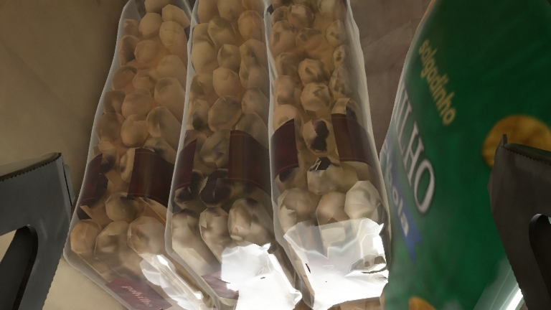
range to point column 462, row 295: 21.5cm.
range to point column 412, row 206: 23.5cm.
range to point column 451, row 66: 21.3cm.
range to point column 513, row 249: 10.5cm.
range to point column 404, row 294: 25.8cm.
